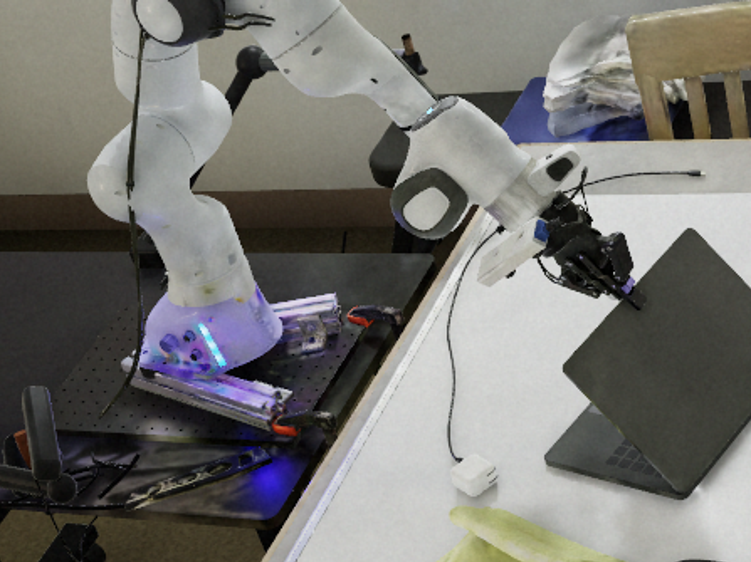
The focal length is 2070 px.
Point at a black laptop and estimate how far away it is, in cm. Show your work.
Location: (726, 336)
Opposite edges: (596, 325), (730, 446)
Size in pixels = √((730 - 596)² + (446 - 325)²) = 181 px
Physical size ≈ 22.5 cm
Distance from the camera = focal length × physical size / size in pixels = 2070 × 22.5 / 181 = 257.3 cm
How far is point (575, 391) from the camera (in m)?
2.754
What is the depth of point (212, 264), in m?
2.873
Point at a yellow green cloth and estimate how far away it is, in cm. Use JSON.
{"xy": [533, 554], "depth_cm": 244.6}
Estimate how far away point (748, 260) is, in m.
2.876
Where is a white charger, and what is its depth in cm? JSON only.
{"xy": [471, 477], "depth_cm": 262.6}
